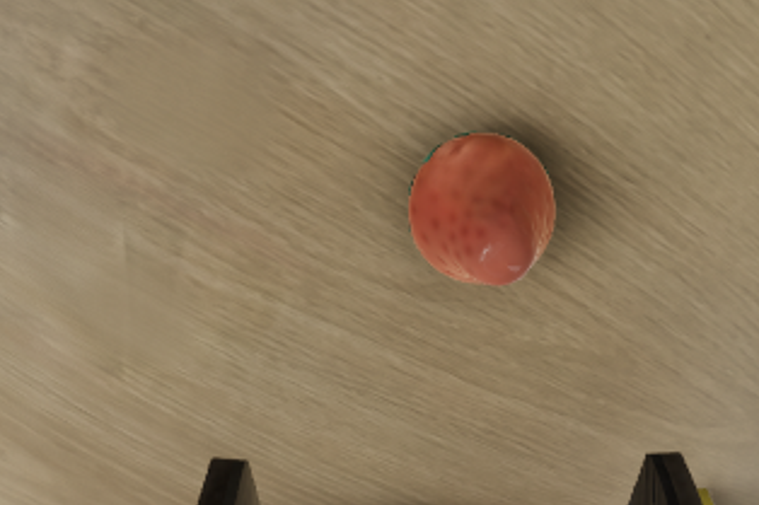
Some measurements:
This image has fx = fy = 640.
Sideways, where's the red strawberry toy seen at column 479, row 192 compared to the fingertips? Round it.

Right 1 centimetre

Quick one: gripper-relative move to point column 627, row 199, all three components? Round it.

Right 6 centimetres, up 2 centimetres and forward 10 centimetres

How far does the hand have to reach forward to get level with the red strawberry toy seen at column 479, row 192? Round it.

6 centimetres

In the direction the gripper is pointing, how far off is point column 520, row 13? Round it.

10 centimetres

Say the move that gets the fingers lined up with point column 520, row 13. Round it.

Right 2 centimetres and up 7 centimetres

